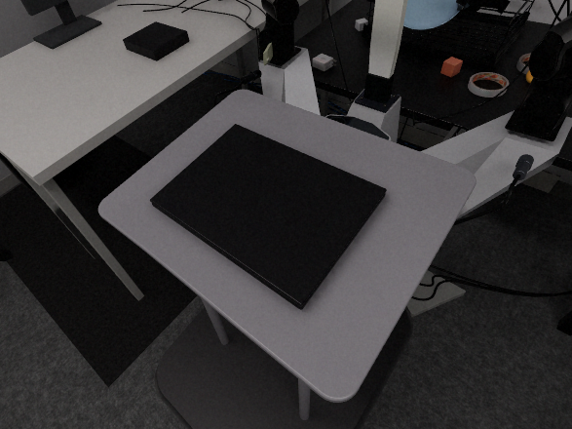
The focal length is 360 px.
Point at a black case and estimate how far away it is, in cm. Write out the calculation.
Location: (168, 36)
Endpoints: (135, 52), (179, 28)
Size in the image = √((179 - 135)² + (52 - 28)²) = 50 px
Actual size ≈ 15.7 cm
Distance = focal length · actual size / size in the image = 360 · 15.7 / 50 = 113.0 cm
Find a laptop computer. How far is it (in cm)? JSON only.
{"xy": [278, 233], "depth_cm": 52.4}
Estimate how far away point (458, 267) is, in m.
1.36
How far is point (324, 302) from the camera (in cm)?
46.8
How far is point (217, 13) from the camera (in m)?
1.27
